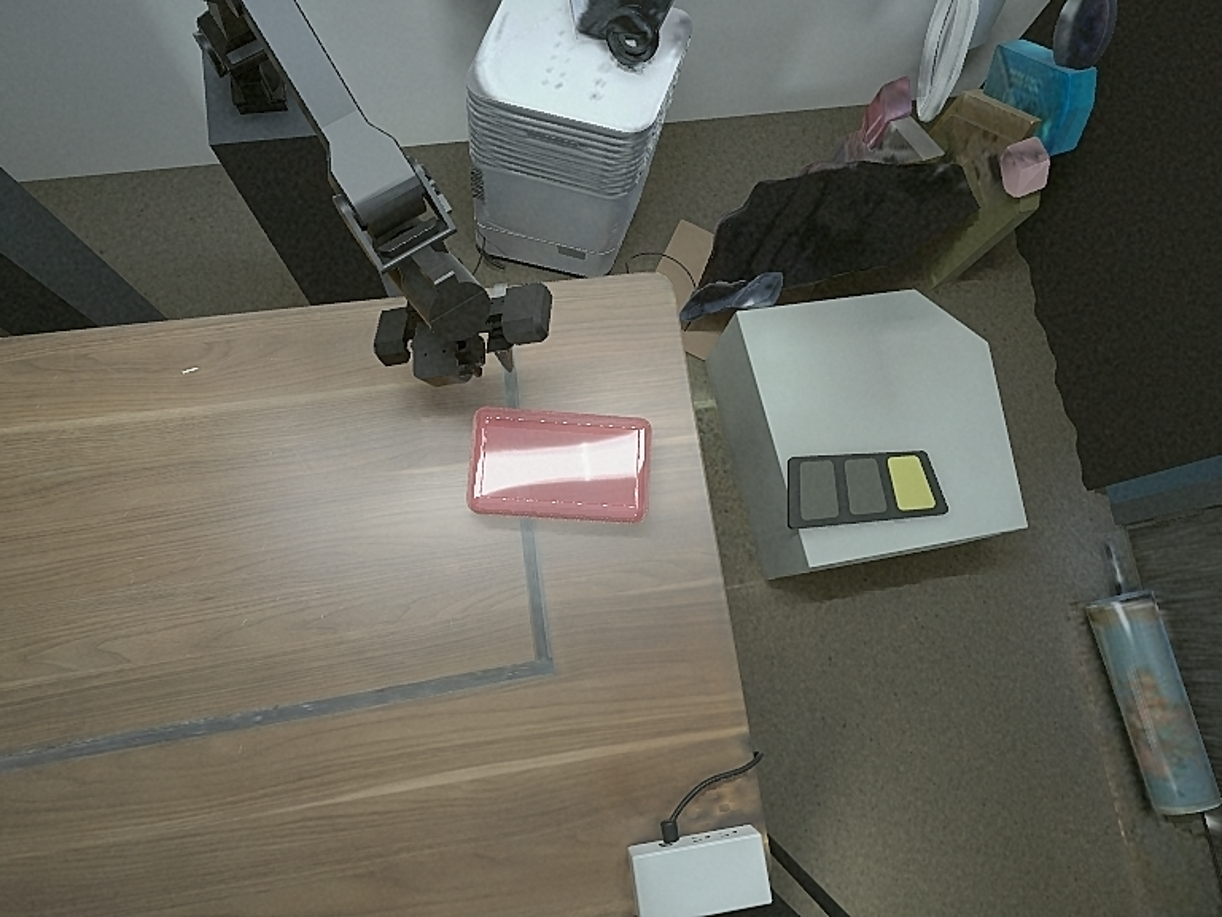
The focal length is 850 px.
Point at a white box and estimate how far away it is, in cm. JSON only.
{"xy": [780, 389], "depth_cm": 165.7}
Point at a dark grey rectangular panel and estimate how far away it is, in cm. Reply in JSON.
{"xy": [912, 473], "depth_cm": 162.5}
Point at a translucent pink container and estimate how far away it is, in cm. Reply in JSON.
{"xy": [589, 452], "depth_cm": 95.8}
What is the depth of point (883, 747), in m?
1.835
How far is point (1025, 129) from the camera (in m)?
1.682
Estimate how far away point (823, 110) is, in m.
2.165
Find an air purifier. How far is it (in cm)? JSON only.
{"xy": [546, 67], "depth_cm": 143.7}
